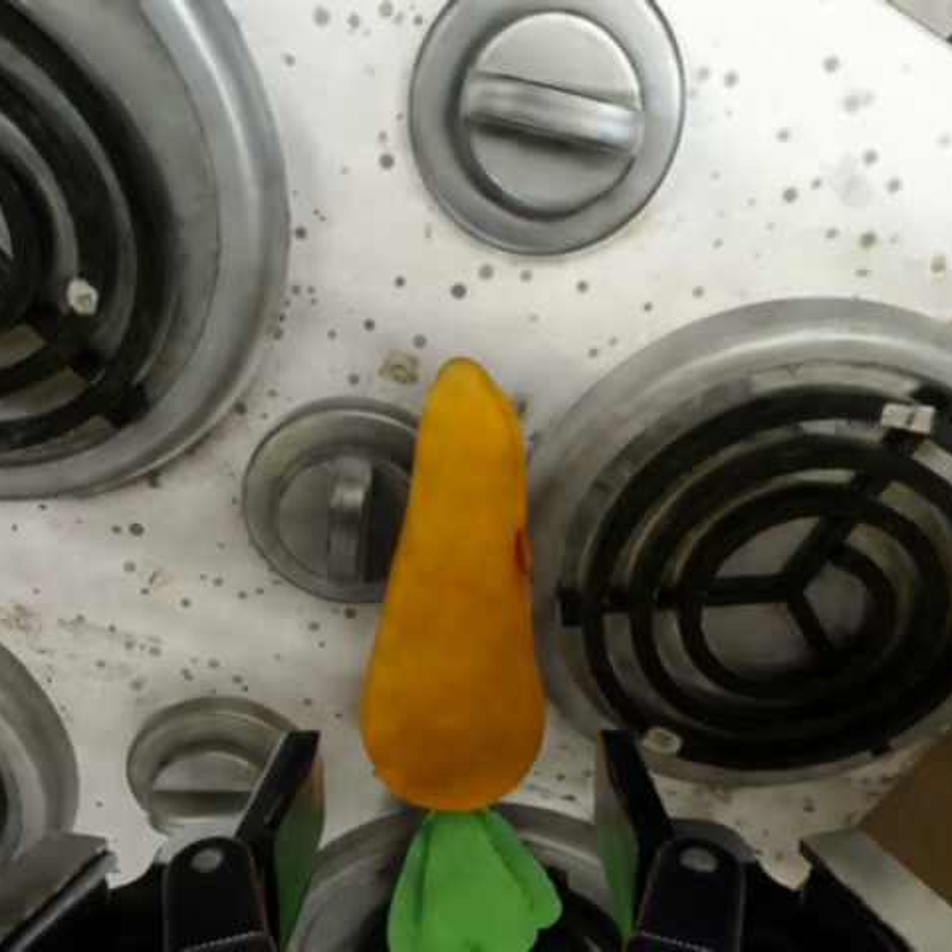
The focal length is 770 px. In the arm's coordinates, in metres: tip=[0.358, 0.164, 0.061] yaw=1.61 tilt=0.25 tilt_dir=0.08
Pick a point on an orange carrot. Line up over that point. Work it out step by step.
Orange carrot: pixel (451, 603)
Where the gripper would land: (459, 721)
Gap right in the image: about -0.001 m
Gap up in the image: about 0.029 m
Image right, in the arm's axes = (cos(yaw), sin(yaw)) = (cos(1.61), sin(1.61)) = (-0.039, 0.999)
Image up, in the arm's axes = (-sin(yaw), cos(yaw)) = (-0.999, -0.039)
Move = gap right * image right + gap up * image up = -0.001 * (-0.039, 0.999) + 0.029 * (-0.999, -0.039) = (-0.029, -0.002) m
New position = tip + move = (0.358, 0.164) + (-0.029, -0.002) = (0.329, 0.162) m
Distance to move = sqrt((-0.029)^2 + (-0.002)^2) = 0.029 m
Lined up before moving (within 0.02 m)? 0.029 >= 0.02, so no
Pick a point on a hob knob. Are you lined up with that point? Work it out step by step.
Hob knob: pixel (570, 145)
Where the gripper would land: (459, 721)
Gap right in the image: about 0.023 m
Gap up in the image: about 0.115 m
Image right, in the arm's axes = (cos(yaw), sin(yaw)) = (cos(1.61), sin(1.61)) = (-0.039, 0.999)
Image up, in the arm's axes = (-sin(yaw), cos(yaw)) = (-0.999, -0.039)
Move = gap right * image right + gap up * image up = 0.023 * (-0.039, 0.999) + 0.115 * (-0.999, -0.039) = (-0.116, 0.018) m
New position = tip + move = (0.358, 0.164) + (-0.116, 0.018) = (0.242, 0.182) m
Distance to move = sqrt((-0.116)^2 + 0.018^2) = 0.117 m
Lined up (within 0.02 m)? 0.117 >= 0.02, so no
